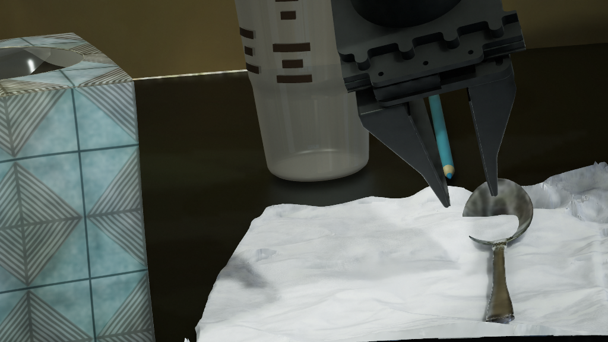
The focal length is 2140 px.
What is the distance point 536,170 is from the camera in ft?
3.88

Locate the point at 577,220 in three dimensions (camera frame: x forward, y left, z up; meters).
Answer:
(1.073, -0.137, -0.025)

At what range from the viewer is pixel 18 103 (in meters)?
0.90

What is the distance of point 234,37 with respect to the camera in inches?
57.30

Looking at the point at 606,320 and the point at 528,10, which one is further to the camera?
the point at 528,10

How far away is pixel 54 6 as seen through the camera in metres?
1.45

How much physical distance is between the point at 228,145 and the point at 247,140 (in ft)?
0.05

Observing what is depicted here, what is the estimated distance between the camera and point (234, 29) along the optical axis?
1454 mm

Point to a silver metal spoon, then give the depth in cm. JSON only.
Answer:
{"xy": [516, 196], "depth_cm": 107.8}

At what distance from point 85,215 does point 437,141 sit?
36.0 cm

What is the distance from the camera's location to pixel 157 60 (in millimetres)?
1461

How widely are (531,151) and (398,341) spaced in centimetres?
29.2

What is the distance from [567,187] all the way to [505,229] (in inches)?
2.35

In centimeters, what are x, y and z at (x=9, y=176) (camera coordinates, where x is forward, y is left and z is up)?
(90.8, 12.5, -0.2)

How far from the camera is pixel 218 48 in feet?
4.78

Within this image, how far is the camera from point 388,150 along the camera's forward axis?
1245mm

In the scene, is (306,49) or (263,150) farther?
(263,150)

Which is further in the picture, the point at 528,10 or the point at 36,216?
the point at 528,10
